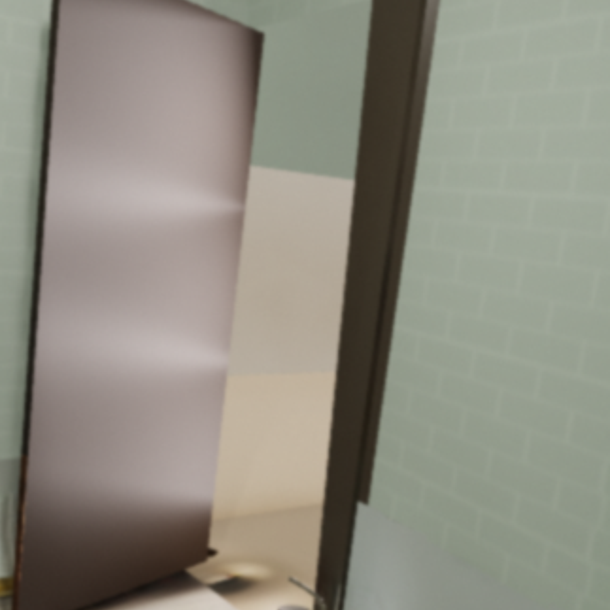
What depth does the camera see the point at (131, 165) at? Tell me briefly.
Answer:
2.97 m from the camera.
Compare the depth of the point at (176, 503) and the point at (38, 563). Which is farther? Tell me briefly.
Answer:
Farther: the point at (176, 503)
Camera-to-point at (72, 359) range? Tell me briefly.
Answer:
Somewhere near 2.86 m.
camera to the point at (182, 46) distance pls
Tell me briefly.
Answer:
Roughly 3.10 m.
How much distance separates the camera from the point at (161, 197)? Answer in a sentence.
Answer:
I'd say 3.12 m.
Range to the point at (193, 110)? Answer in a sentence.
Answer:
It's about 3.20 m away.
